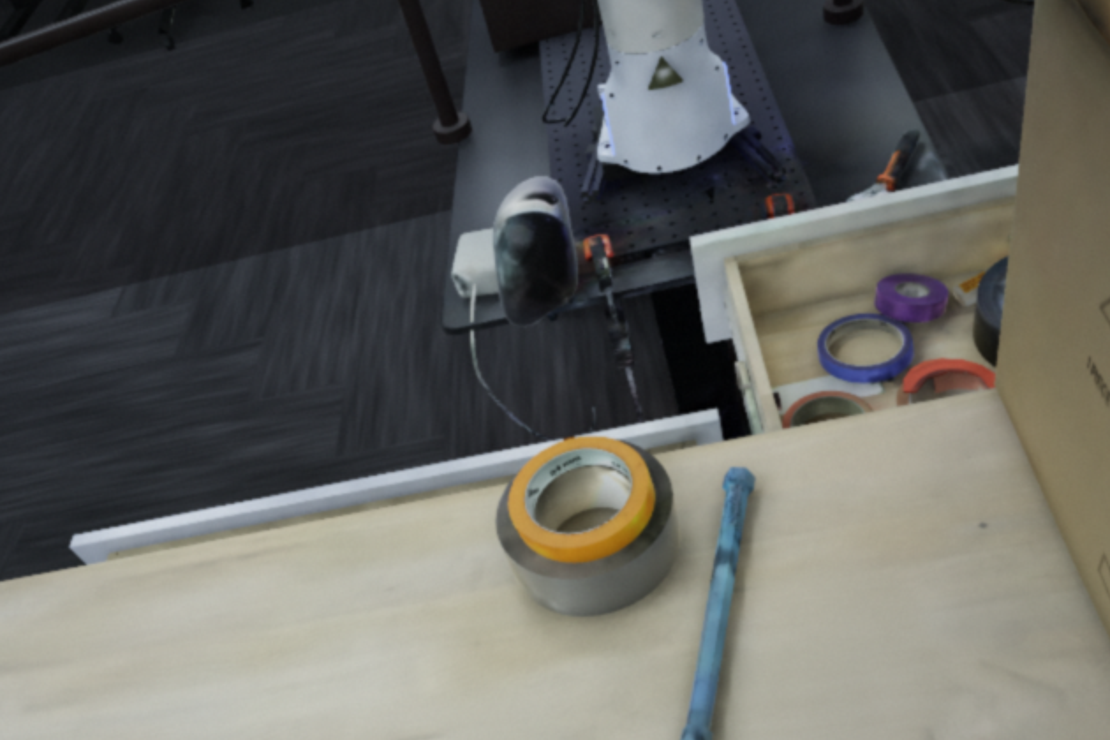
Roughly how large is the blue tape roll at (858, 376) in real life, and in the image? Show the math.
True size ≈ 9.5 cm
Opposite edges: (817, 348), (914, 348)
Apparent size = 914 - 817 = 97 px
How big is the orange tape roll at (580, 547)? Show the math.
True size ≈ 10.2 cm
Opposite edges: (518, 531), (646, 467)
Apparent size = sqrt((646 - 518)^2 + (531 - 467)^2) = 143 px
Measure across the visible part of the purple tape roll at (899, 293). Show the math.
True size ≈ 7.3 cm
Opposite edges: (873, 297), (947, 297)
Apparent size = 947 - 873 = 74 px
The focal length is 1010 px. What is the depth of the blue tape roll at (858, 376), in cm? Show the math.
Distance from the camera = focal length * true size / apparent size = 1010 * 9.5 / 97 = 98.9 cm
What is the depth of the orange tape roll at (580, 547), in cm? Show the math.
Distance from the camera = focal length * true size / apparent size = 1010 * 10.2 / 143 = 72.0 cm
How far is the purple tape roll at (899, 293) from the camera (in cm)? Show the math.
Distance from the camera = focal length * true size / apparent size = 1010 * 7.3 / 74 = 99.6 cm
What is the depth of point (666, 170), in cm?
118.8
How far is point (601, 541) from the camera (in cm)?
68.6
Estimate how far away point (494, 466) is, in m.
1.13
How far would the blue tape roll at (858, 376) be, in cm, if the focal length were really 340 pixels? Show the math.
Distance from the camera = focal length * true size / apparent size = 340 * 9.5 / 97 = 33.3 cm
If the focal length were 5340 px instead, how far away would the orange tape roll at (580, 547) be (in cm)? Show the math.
Distance from the camera = focal length * true size / apparent size = 5340 * 10.2 / 143 = 380.9 cm
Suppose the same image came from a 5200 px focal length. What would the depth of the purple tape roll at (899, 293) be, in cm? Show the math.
Distance from the camera = focal length * true size / apparent size = 5200 * 7.3 / 74 = 513.0 cm
